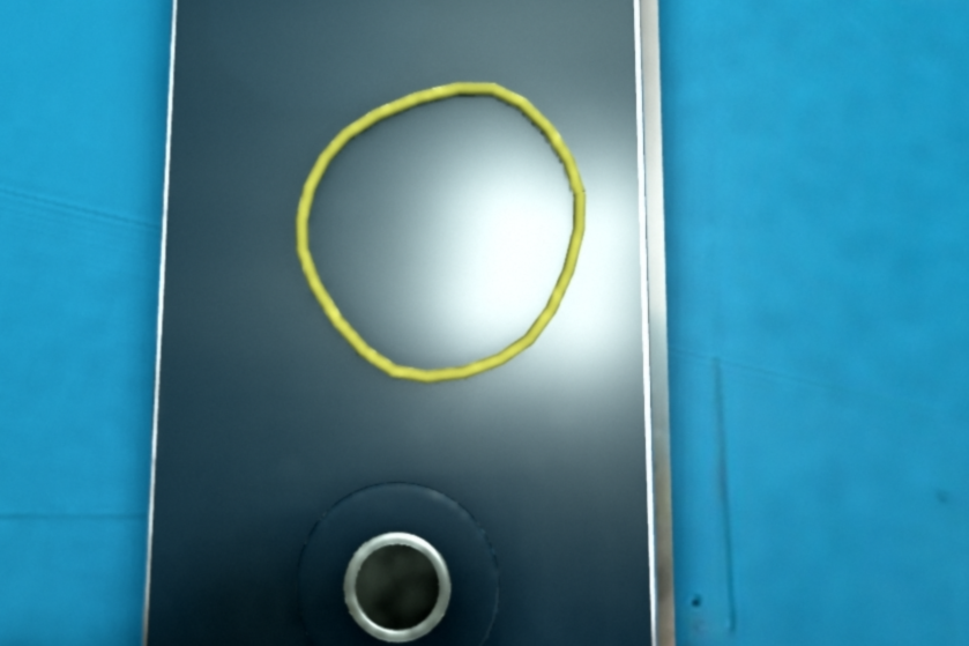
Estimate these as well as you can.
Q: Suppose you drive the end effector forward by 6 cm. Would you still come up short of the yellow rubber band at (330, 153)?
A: Yes.
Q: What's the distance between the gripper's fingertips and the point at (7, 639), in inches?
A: Approx. 4.5 in.
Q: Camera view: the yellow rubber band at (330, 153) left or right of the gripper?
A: Left.
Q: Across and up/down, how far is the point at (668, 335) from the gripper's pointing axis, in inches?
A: 1.7 in right / 1.1 in down.
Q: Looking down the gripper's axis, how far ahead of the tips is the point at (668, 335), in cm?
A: Approx. 9.3 cm.
